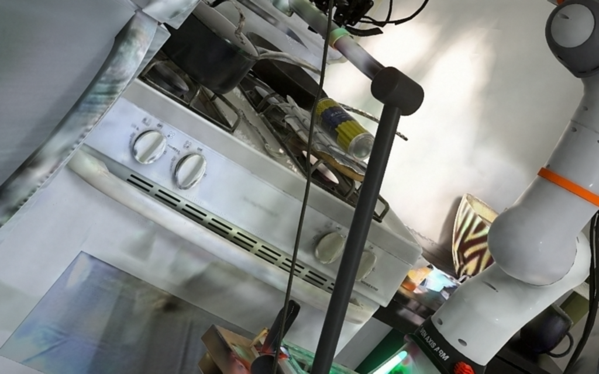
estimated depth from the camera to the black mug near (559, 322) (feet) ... 12.1
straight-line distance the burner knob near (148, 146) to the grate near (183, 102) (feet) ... 0.4
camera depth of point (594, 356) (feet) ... 13.5
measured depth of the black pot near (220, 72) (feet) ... 8.1
